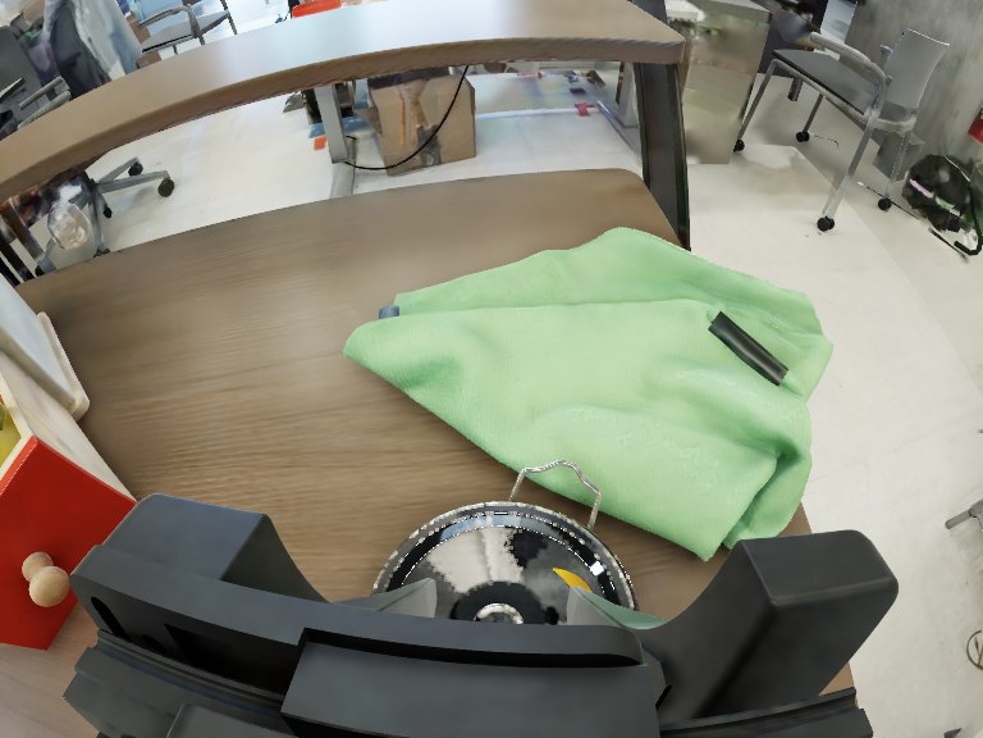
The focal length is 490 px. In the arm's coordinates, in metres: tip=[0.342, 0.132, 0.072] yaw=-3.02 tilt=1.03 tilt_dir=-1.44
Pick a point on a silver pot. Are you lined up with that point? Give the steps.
Silver pot: at (580, 473)
Spot straight below the gripper: (502, 599)
Offset right in the image ~ 0.029 m
Offset up in the image ~ 0.055 m
Image right, in the arm's axes = (cos(yaw), sin(yaw)) = (cos(-3.02), sin(-3.02)) = (-0.993, -0.121)
Image up, in the arm's axes = (-sin(yaw), cos(yaw)) = (0.121, -0.993)
Move = offset right * image right + offset up * image up = 0.029 * (-0.993, -0.121) + 0.055 * (0.121, -0.993) = (-0.022, -0.058) m
New position = tip + move = (0.342, 0.132) + (-0.022, -0.058) = (0.320, 0.074) m
Length of the move = sqrt((-0.022)**2 + (-0.058)**2) = 0.062 m
Lined up (within 0.02 m)? 0.062 >= 0.02, so no
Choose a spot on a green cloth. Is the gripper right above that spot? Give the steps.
Green cloth: at (700, 434)
Spot straight below the gripper: (502, 599)
Offset right in the image ~ 0.090 m
Offset up in the image ~ 0.081 m
Image right, in the arm's axes = (cos(yaw), sin(yaw)) = (cos(-3.02), sin(-3.02)) = (-0.993, -0.121)
Image up, in the arm's axes = (-sin(yaw), cos(yaw)) = (0.121, -0.993)
Move = offset right * image right + offset up * image up = 0.090 * (-0.993, -0.121) + 0.081 * (0.121, -0.993) = (-0.080, -0.091) m
New position = tip + move = (0.342, 0.132) + (-0.080, -0.091) = (0.262, 0.041) m
Length of the move = sqrt((-0.080)**2 + (-0.091)**2) = 0.121 m
Lined up (within 0.02 m)? 0.121 >= 0.02, so no
